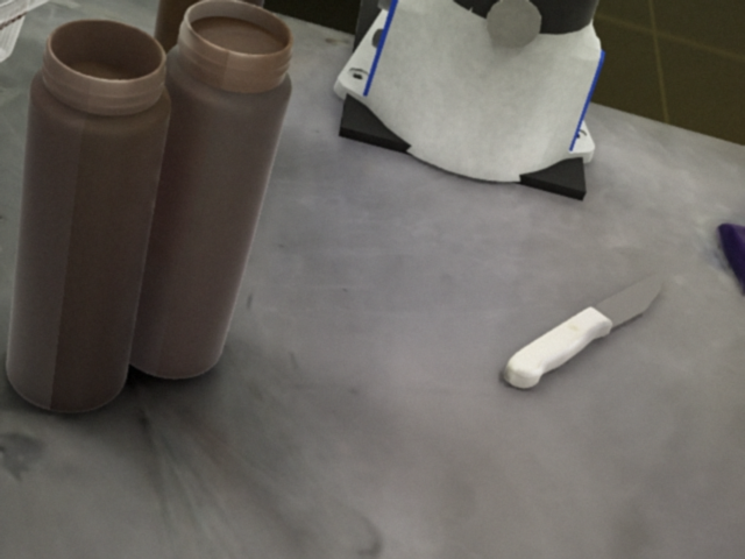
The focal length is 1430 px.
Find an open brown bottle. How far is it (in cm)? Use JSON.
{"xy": [78, 149], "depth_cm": 58.3}
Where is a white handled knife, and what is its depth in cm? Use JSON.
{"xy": [520, 376], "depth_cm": 78.0}
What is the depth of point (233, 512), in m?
0.659
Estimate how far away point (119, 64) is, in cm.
61.7
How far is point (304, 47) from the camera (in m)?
1.030
